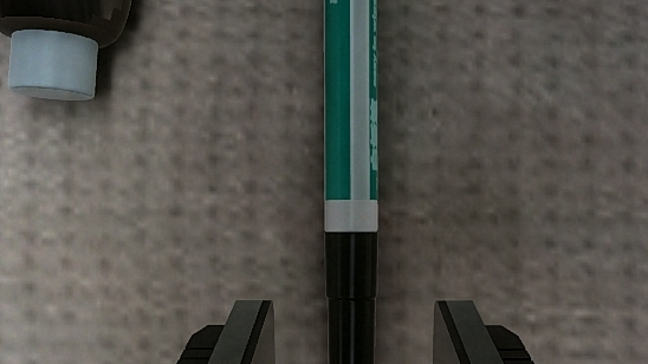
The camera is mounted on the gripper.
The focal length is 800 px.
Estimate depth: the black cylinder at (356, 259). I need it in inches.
9.1
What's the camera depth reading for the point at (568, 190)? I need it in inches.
9.6
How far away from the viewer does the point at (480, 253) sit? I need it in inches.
9.6
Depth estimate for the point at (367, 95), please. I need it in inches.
9.2
